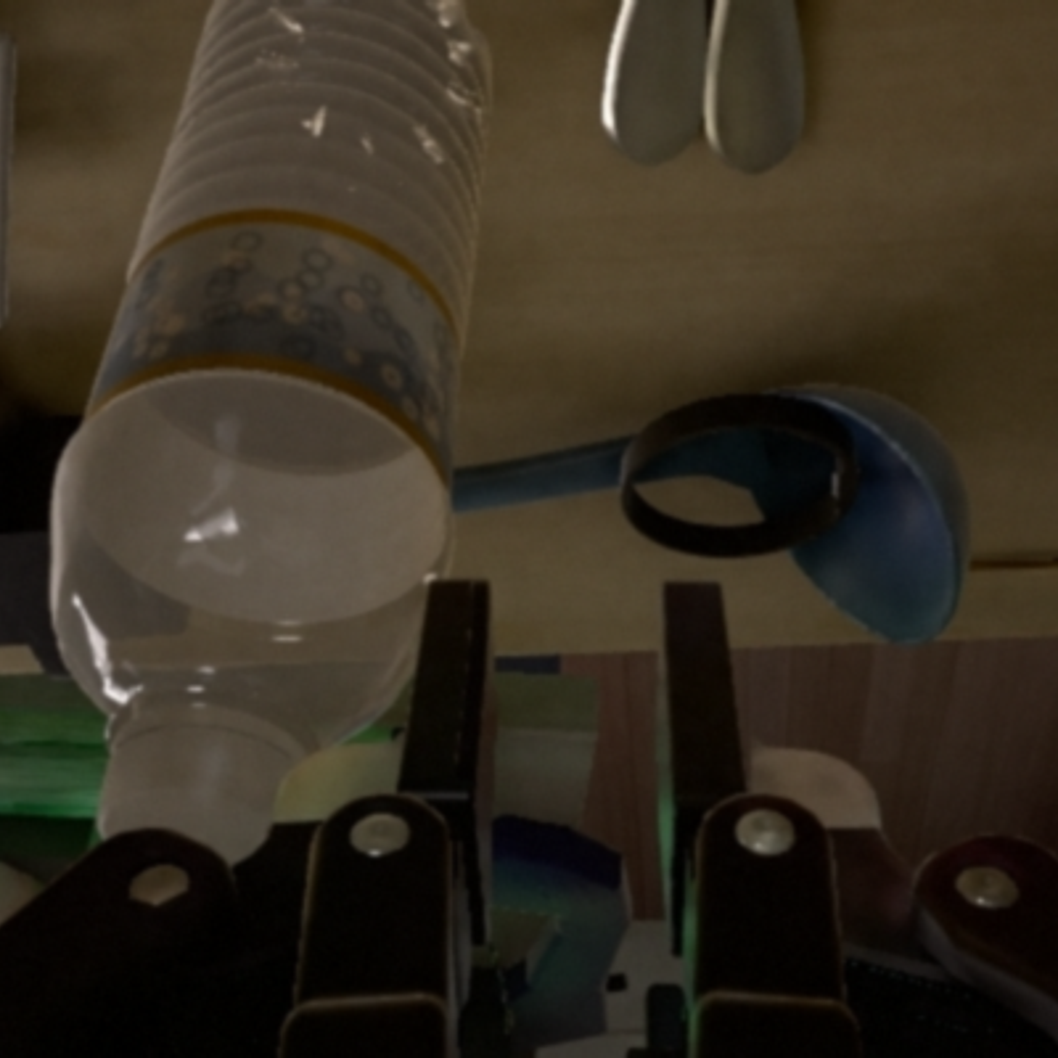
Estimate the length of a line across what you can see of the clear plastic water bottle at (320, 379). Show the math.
True size ≈ 5.8 cm
Opposite edges: (103, 361), (458, 391)
Apparent size = √((458 − 103)² + (391 − 361)²) = 356 px
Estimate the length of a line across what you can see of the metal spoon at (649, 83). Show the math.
True size ≈ 2.3 cm
Opposite edges: (606, 83), (706, 83)
Apparent size = 706 − 606 = 100 px
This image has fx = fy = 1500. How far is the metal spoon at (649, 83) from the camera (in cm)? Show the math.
Distance from the camera = focal length × true size ÷ apparent size = 1500 × 2.3 ÷ 100 = 34.5 cm
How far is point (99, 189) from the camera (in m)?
0.367
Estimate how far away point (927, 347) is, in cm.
40.6
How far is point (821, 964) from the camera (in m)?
0.116
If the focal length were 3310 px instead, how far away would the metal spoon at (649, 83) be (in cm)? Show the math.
Distance from the camera = focal length × true size ÷ apparent size = 3310 × 2.3 ÷ 100 = 76.1 cm
